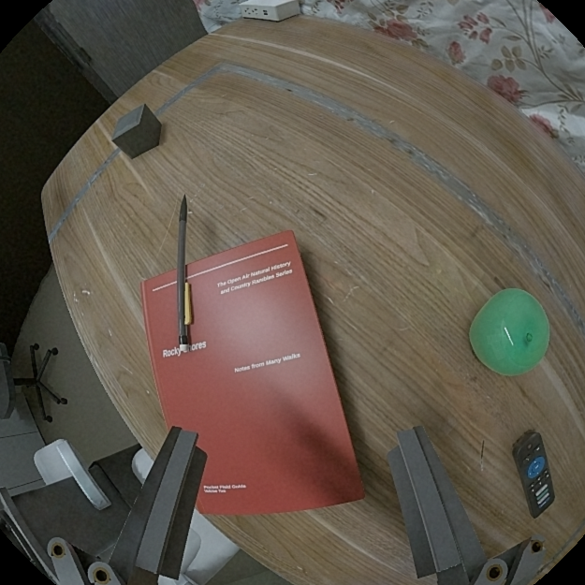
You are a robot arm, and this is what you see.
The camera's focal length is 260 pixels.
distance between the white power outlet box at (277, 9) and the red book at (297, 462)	76.1 cm.
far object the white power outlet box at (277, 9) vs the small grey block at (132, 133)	The white power outlet box.
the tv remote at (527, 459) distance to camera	14.9 cm.
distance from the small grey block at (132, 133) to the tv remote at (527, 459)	62.6 cm.
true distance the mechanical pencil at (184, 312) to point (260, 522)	23.6 cm.
